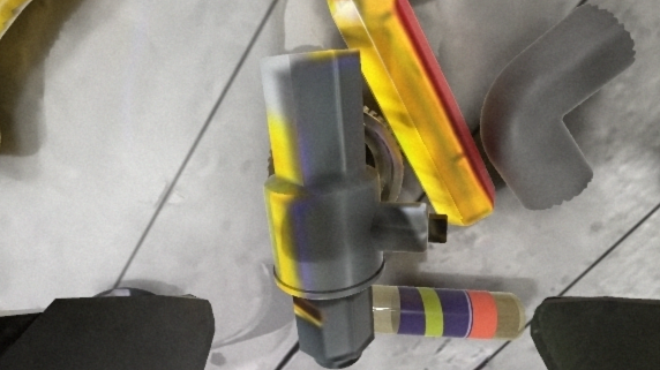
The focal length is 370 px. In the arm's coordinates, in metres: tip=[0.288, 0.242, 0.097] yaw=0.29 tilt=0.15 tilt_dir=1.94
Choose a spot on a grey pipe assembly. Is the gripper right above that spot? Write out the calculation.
Grey pipe assembly: pixel (315, 263)
Where the gripper would land: (362, 241)
Offset right in the picture ≈ -0.015 m
Offset up in the picture ≈ -0.005 m
Picture right, in the arm's axes = (cos(yaw), sin(yaw)) = (cos(0.29), sin(0.29)) = (0.958, 0.286)
Picture up, in the arm's axes = (-sin(yaw), cos(yaw)) = (-0.286, 0.958)
Move = offset right × picture right + offset up × picture up = -0.015 × (0.958, 0.286) + (-0.005) × (-0.286, 0.958) = (-0.013, -0.009) m
New position = tip + move = (0.288, 0.242) + (-0.013, -0.009) = (0.275, 0.233) m
Length of the move = √((-0.013)² + (-0.009)²) = 0.016 m
Lined up (within 0.02 m)? 0.016 < 0.02, so yes
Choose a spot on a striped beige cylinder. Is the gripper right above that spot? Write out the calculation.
Striped beige cylinder: pixel (422, 302)
Where the gripper would land: (362, 241)
Offset right in the picture ≈ 0.032 m
Offset up in the picture ≈ -0.048 m
Picture right, in the arm's axes = (cos(yaw), sin(yaw)) = (cos(0.29), sin(0.29)) = (0.958, 0.286)
Picture up, in the arm's axes = (-sin(yaw), cos(yaw)) = (-0.286, 0.958)
Move = offset right × picture right + offset up × picture up = 0.032 × (0.958, 0.286) + (-0.048) × (-0.286, 0.958) = (0.044, -0.037) m
New position = tip + move = (0.288, 0.242) + (0.044, -0.037) = (0.332, 0.205) m
Length of the move = √(0.044² + (-0.037)²) = 0.057 m
Lined up (within 0.02 m)? 0.057 ≥ 0.02, so no
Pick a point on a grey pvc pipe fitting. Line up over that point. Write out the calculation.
Grey pvc pipe fitting: pixel (545, 164)
Where the gripper would land: (362, 241)
Offset right in the picture ≈ 0.067 m
Offset up in the picture ≈ 0.020 m
Picture right, in the arm's axes = (cos(yaw), sin(yaw)) = (cos(0.29), sin(0.29)) = (0.958, 0.286)
Picture up, in the arm's axes = (-sin(yaw), cos(yaw)) = (-0.286, 0.958)
Move = offset right × picture right + offset up × picture up = 0.067 × (0.958, 0.286) + 0.020 × (-0.286, 0.958) = (0.058, 0.038) m
New position = tip + move = (0.288, 0.242) + (0.058, 0.038) = (0.346, 0.280) m
Length of the move = √(0.058² + 0.038²) = 0.069 m
Lined up already (within 0.02 m)? 0.069 ≥ 0.02, so no
